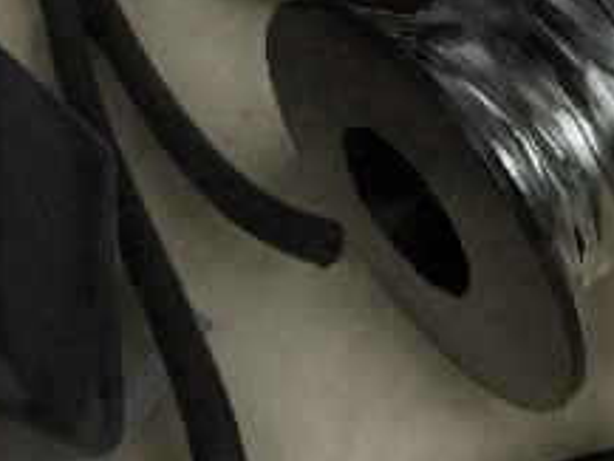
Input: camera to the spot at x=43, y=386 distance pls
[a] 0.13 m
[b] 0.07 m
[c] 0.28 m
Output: [a] 0.13 m
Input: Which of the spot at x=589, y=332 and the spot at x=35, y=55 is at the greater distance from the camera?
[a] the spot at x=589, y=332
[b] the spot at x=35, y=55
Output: [b] the spot at x=35, y=55
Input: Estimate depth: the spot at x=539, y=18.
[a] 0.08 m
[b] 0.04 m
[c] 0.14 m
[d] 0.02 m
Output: [c] 0.14 m
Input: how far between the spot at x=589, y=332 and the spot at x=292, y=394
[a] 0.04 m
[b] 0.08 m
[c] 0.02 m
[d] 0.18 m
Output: [a] 0.04 m
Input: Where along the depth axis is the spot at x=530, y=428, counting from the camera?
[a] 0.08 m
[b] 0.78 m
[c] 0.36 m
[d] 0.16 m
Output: [d] 0.16 m
